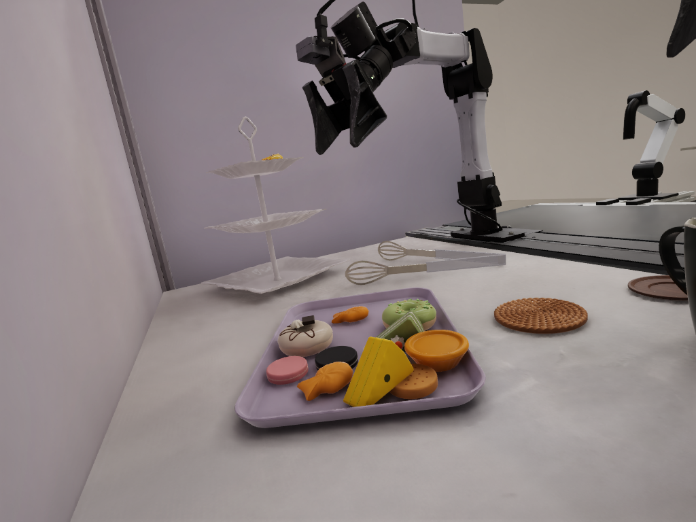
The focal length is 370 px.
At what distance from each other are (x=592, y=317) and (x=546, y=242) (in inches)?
16.07

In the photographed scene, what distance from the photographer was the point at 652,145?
1.17 metres

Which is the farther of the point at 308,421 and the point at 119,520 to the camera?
the point at 308,421

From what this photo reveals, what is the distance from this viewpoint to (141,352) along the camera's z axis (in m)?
0.55

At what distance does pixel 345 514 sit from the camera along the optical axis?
226 mm

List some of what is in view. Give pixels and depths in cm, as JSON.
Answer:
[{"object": "small tan pastry", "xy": [417, 387], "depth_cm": 32.4}, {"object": "pink macaron", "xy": [288, 373], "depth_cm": 38.3}, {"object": "orange round disc", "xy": [434, 345], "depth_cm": 37.3}]

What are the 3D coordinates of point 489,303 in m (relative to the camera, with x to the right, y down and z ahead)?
(0.198, 0.060, 0.524)

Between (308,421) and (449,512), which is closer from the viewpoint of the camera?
(449,512)

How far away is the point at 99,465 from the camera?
0.31 m

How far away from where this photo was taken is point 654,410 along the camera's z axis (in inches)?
10.68

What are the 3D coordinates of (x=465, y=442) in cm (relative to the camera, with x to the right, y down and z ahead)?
(8.5, 13.1, 26.9)

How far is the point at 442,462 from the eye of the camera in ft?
0.83

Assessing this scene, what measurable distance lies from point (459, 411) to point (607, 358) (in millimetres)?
159

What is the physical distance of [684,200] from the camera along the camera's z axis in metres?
1.16

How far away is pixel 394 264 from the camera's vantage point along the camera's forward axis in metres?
0.84

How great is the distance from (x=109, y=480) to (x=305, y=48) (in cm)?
59.5

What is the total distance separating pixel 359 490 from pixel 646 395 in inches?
9.17

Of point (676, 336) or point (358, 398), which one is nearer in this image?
point (358, 398)
